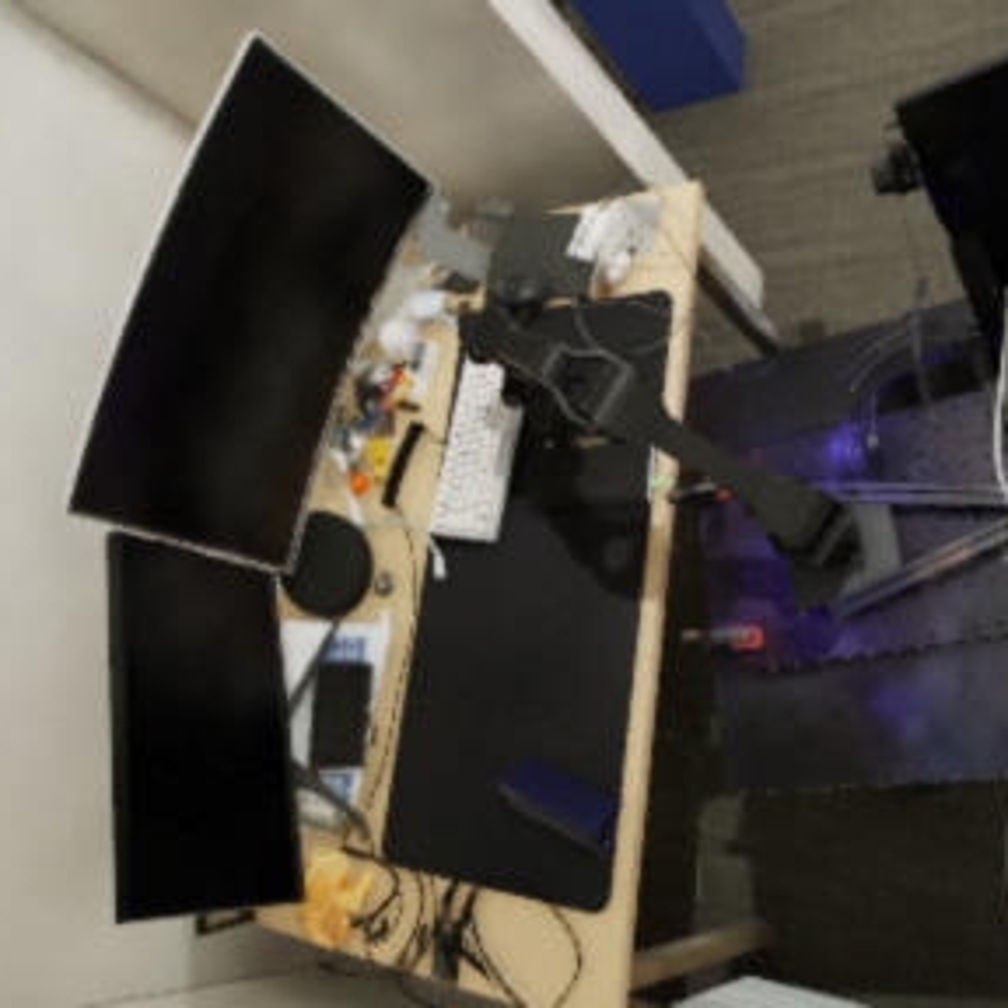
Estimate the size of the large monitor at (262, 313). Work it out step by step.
Real size: about 71.7 cm
Opposite edges: (157, 538), (356, 116)
Size in the image = sqrt((356 - 157)^2 + (538 - 116)^2) = 467 px
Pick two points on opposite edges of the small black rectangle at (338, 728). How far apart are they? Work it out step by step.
Real size: about 16.7 cm
Opposite edges: (336, 769), (344, 662)
Size in the image = sqrt((344 - 336)^2 + (769 - 662)^2) = 107 px
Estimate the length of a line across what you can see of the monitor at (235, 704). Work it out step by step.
Real size: about 51.0 cm
Opposite edges: (232, 564), (241, 909)
Size in the image = sqrt((241 - 232)^2 + (909 - 564)^2) = 345 px
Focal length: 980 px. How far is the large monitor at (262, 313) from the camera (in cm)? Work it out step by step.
Depth = focal length * real size / size in the image = 980 * 71.7 / 467 = 150.5 cm
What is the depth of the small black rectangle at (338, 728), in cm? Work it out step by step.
Depth = focal length * real size / size in the image = 980 * 16.7 / 107 = 153.0 cm
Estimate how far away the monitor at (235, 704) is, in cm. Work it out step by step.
Depth = focal length * real size / size in the image = 980 * 51.0 / 345 = 144.9 cm
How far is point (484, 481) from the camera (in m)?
1.543
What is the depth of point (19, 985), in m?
1.473
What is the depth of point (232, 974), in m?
1.803
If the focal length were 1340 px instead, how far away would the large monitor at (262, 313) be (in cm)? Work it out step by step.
Depth = focal length * real size / size in the image = 1340 * 71.7 / 467 = 205.7 cm
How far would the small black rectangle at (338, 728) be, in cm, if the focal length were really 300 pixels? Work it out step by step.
Depth = focal length * real size / size in the image = 300 * 16.7 / 107 = 46.8 cm
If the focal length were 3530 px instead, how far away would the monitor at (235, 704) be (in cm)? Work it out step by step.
Depth = focal length * real size / size in the image = 3530 * 51.0 / 345 = 521.8 cm
